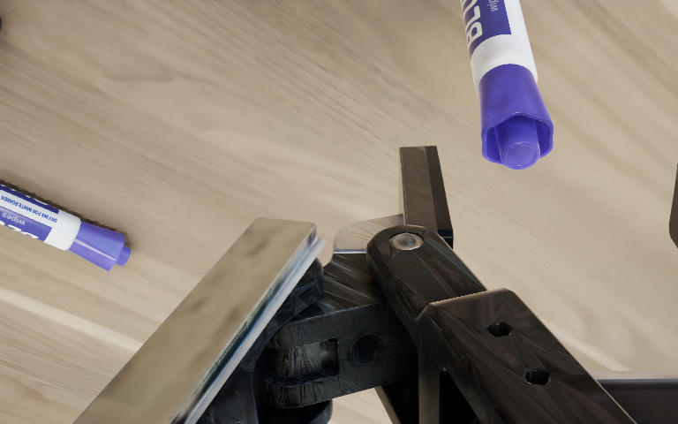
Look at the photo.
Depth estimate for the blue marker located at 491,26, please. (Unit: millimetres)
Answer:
231
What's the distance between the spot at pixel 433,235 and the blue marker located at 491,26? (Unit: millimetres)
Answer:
128
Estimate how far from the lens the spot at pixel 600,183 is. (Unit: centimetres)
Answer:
38.2
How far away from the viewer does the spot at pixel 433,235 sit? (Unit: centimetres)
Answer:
12.1
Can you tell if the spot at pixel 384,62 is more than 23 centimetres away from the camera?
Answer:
Yes.
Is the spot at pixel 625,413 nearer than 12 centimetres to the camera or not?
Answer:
Yes.
